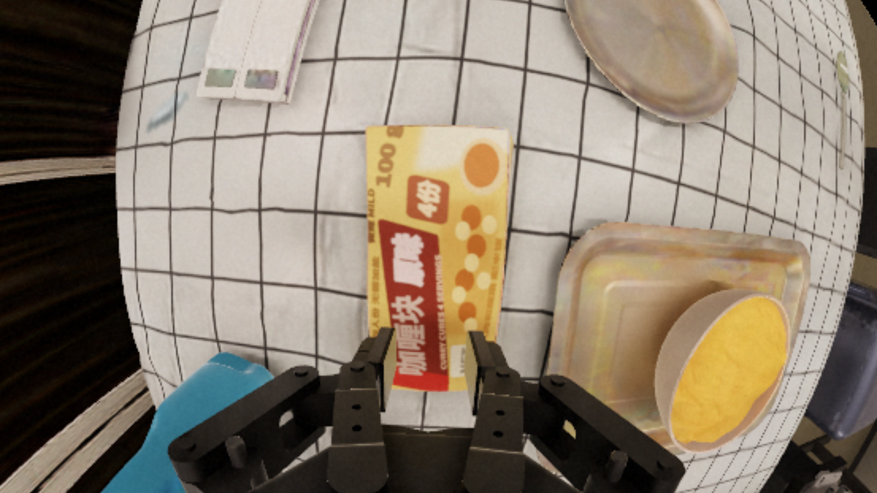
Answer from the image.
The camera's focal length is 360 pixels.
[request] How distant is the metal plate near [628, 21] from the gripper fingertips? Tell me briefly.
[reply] Close to 23.2 centimeters.
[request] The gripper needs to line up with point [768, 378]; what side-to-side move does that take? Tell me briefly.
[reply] Should be 24.3 centimeters to the right.
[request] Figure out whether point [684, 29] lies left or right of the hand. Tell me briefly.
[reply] Right!
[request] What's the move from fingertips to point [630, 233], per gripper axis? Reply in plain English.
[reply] 11.3 centimeters to the right, 5.2 centimeters up and 4.2 centimeters forward, relative to the hand.
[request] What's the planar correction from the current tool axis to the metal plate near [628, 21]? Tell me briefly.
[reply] Move 12.3 centimeters to the right and 18.9 centimeters up.
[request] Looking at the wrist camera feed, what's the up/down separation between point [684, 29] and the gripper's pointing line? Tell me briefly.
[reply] Looks like 19.7 centimeters up.
